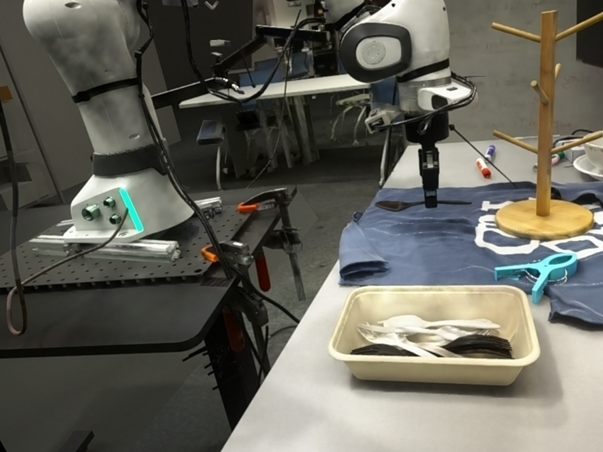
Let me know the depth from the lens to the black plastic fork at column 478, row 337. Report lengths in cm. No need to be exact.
51 cm
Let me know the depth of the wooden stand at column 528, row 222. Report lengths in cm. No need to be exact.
78 cm
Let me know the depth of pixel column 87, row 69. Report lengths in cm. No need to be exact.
71 cm
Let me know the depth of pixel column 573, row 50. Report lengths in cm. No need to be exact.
167 cm
